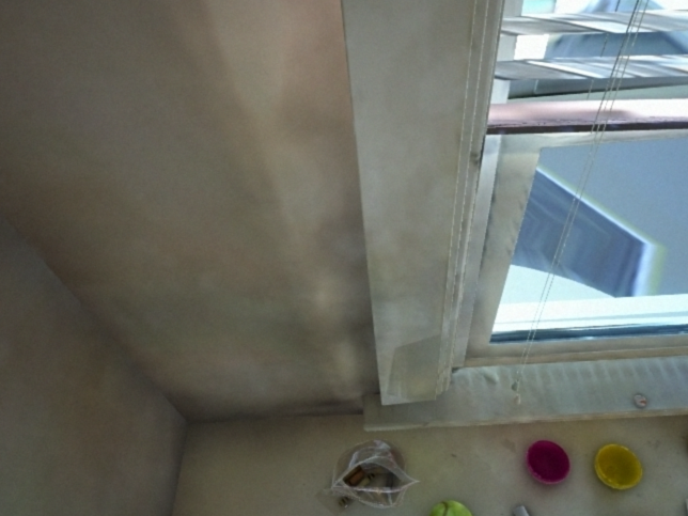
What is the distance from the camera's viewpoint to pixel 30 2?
32.8 centimetres

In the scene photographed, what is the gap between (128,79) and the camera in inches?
14.53

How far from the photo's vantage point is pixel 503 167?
1.556ft

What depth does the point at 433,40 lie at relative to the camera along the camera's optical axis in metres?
0.321

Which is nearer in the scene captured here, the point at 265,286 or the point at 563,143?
the point at 563,143

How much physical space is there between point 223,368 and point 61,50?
18.02 inches

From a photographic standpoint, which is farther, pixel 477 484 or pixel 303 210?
pixel 477 484

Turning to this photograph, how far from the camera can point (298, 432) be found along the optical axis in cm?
81.3

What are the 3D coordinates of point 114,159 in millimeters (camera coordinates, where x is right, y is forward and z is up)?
(-194, 424, 83)

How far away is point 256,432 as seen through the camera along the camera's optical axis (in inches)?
32.29

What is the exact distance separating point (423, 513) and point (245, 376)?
12.80 inches

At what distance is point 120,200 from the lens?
459 mm

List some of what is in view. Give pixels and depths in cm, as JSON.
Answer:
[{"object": "yellow cup", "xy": [610, 464], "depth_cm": 73.1}, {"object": "magenta bowl", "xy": [556, 468], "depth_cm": 73.3}, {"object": "clear plastic bag", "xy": [379, 458], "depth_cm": 69.7}]

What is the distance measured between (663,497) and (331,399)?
1.613ft

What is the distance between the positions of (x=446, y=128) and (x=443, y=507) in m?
0.527

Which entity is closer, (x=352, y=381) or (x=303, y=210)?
(x=303, y=210)

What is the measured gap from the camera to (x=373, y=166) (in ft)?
1.305

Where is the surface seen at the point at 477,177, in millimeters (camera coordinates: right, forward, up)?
(115, 433, 69)
